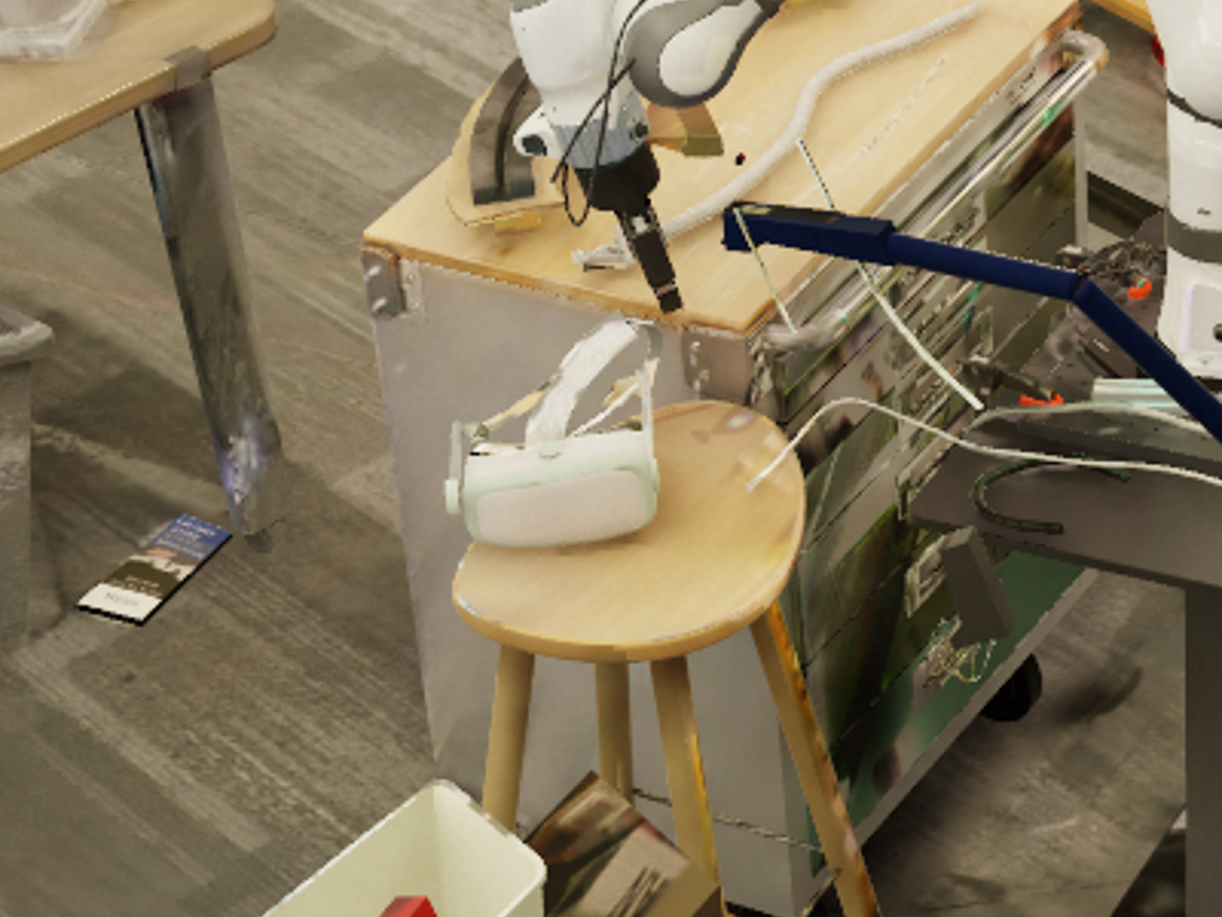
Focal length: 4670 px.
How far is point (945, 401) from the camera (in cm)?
495.5
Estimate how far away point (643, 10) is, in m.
4.216
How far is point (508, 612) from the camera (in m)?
4.385
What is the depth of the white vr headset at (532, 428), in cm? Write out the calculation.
Physical span ~ 19.9 cm
Edges: (452, 427), (653, 431)
Span in the image = sqrt((653 - 452)**2 + (431 - 427)**2) = 201 px
Depth = focal length * physical span / span in the image = 4670 * 19.9 / 201 = 462.4 cm
